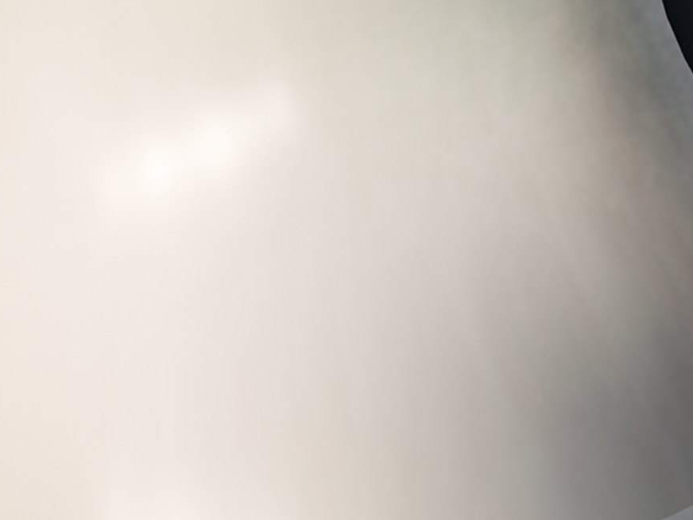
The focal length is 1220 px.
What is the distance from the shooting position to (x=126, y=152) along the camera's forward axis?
42mm

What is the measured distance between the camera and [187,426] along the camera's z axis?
0.040 m

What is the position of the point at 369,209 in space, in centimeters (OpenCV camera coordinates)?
(0.1, -0.2, 4.1)

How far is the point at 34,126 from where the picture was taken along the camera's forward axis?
43 millimetres

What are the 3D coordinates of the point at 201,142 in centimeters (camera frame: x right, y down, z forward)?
(-0.5, -0.4, 4.1)

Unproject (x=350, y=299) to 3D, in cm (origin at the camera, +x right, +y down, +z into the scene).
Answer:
(0.0, 0.1, 4.0)

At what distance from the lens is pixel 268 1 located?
0.040 metres

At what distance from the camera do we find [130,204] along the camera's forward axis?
0.042 m

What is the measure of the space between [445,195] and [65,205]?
13 mm

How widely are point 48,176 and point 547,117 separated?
18 mm

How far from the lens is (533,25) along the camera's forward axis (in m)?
0.043

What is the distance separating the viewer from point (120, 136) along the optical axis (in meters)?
0.042

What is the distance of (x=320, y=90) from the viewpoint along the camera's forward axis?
0.041m

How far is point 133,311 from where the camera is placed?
1.62 inches

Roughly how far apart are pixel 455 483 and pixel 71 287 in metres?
0.015
